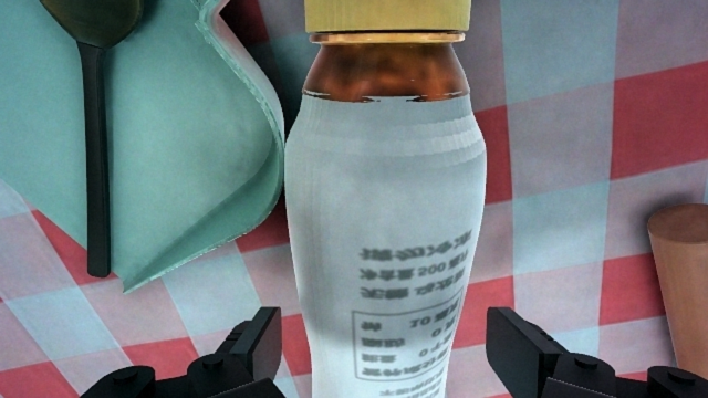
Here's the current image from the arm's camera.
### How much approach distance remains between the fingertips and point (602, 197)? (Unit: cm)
1.6

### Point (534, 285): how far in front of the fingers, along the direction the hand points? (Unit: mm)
31

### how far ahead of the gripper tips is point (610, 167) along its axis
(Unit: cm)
1.1

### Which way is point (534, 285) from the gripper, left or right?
right

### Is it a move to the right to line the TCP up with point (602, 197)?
Yes.

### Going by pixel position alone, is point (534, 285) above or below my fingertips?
Above.

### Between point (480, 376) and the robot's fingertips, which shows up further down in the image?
Point (480, 376).

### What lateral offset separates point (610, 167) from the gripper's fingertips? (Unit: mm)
92 to the right

